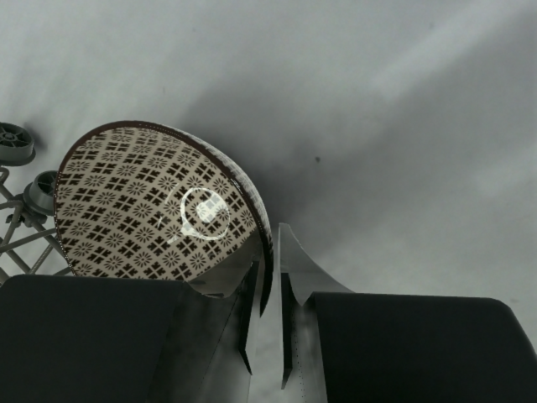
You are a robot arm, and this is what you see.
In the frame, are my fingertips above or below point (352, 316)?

above

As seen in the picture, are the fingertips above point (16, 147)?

no

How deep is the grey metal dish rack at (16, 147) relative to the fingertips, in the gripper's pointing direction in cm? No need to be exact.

8 centimetres

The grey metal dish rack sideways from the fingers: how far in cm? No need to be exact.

18 centimetres left

